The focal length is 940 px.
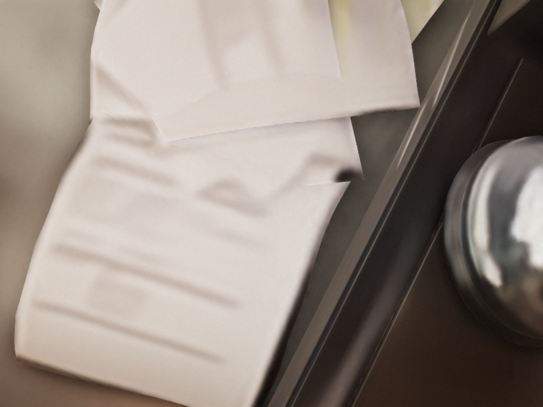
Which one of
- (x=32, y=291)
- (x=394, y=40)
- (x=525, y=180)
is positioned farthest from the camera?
(x=394, y=40)

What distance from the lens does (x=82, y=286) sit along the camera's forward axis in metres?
0.285

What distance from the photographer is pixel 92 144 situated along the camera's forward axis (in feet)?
0.971

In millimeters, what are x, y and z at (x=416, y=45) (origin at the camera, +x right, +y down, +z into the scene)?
(52, -57, 339)

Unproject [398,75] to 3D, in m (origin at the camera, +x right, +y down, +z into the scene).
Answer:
(0.040, -0.041, 0.301)

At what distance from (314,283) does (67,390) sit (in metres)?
0.090

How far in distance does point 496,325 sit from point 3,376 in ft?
0.518

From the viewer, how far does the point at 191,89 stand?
297mm

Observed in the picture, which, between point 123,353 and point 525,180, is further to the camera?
point 123,353

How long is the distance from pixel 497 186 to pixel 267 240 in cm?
7.0

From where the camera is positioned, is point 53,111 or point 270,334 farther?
point 53,111

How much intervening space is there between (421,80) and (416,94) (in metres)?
0.041

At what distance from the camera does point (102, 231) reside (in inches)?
11.25

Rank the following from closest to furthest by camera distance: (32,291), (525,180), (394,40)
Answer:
(525,180), (32,291), (394,40)

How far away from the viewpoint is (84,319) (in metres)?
0.288

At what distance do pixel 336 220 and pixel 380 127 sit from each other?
0.122 feet

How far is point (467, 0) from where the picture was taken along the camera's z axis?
344mm

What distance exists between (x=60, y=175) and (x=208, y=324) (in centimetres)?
7.6

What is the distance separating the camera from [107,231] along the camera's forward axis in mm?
286

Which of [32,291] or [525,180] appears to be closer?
[525,180]

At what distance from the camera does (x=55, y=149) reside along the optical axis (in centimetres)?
31.8

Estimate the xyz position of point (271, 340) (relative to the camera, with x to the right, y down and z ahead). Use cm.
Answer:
(0.0, 4.2, 28.6)

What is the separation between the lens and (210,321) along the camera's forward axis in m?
0.286
